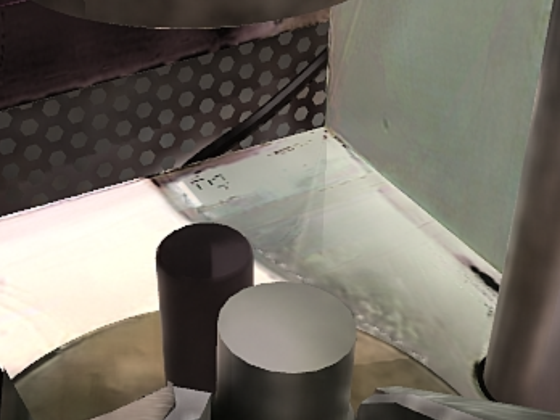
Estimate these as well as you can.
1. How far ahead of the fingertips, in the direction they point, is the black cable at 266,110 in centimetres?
approximately 27.1 cm
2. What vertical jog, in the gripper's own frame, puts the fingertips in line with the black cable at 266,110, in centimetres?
10.8 cm down
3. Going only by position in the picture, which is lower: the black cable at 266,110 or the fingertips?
the fingertips
